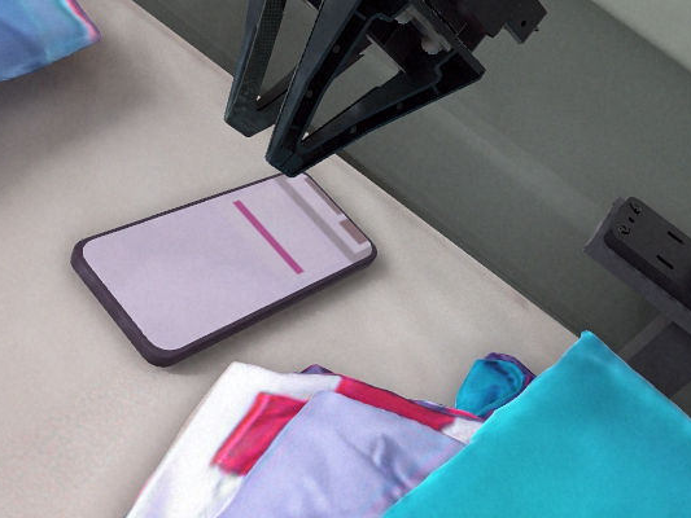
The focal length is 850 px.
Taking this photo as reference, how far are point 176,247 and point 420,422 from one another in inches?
5.90

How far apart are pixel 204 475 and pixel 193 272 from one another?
115mm

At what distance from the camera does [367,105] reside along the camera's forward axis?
314mm

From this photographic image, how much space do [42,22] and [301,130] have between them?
22.5 centimetres

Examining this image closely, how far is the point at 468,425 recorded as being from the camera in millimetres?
399

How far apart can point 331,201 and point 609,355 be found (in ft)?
0.59

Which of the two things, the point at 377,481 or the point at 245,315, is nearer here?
the point at 377,481

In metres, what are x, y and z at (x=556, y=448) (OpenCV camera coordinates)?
(0.098, 0.088, 0.395)

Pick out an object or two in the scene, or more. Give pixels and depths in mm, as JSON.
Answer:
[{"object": "phone", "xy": [240, 247], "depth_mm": 448}]

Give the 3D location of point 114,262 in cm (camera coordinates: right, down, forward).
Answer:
(-11.1, 0.2, 40.6)

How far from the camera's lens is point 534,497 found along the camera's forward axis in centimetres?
37.0

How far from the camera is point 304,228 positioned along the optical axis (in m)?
0.48

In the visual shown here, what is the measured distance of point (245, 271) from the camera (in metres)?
0.44

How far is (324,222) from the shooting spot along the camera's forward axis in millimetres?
492

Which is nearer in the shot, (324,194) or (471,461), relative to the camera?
(471,461)

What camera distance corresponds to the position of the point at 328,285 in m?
0.47

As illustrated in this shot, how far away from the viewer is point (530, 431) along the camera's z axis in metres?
0.40

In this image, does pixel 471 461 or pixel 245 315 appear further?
pixel 245 315
